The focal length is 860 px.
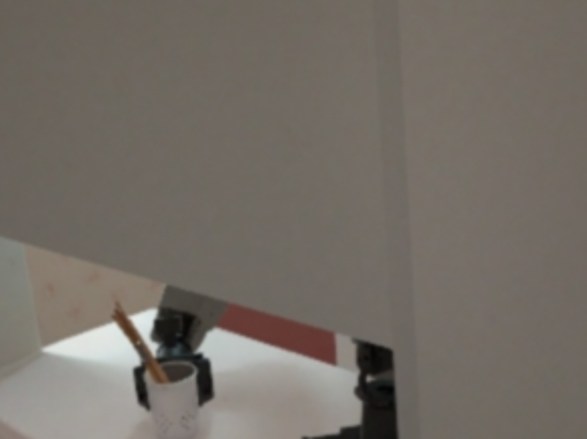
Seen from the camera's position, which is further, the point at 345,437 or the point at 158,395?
the point at 158,395

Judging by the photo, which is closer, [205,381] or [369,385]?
[369,385]

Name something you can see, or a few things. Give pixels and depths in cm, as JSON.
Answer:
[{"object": "white utensil holder", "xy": [171, 409], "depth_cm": 128.0}]

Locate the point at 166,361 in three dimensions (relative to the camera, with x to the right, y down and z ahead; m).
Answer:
(-0.204, 0.229, 1.376)

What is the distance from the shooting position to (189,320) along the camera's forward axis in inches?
59.50

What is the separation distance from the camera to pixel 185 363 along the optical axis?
133.8 cm

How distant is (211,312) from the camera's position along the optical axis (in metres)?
1.519

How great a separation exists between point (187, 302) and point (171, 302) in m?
0.035

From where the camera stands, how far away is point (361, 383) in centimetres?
95.9

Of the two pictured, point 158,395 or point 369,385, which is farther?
point 158,395

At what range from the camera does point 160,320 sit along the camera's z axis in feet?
4.455

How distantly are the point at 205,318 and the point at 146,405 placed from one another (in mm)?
242

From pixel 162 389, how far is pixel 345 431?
0.353m

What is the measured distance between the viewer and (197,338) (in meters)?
1.492

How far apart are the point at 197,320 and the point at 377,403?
59.0 cm

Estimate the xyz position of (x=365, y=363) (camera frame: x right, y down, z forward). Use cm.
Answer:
(8.0, 16.1, 96.0)

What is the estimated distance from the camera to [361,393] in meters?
0.966

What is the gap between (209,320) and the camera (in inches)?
59.70
